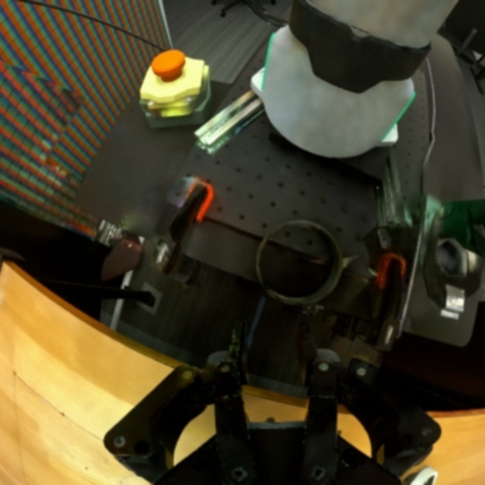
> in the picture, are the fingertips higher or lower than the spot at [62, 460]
higher
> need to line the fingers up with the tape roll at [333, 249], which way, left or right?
right
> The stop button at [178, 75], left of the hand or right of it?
left
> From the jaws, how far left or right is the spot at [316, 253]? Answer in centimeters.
right: 5.0 centimeters
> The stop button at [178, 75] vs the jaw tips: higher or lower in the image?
higher
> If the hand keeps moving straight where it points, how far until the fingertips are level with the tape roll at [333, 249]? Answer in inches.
3.7 inches
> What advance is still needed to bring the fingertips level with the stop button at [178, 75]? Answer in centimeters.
15.3 centimeters
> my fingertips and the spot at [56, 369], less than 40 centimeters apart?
yep
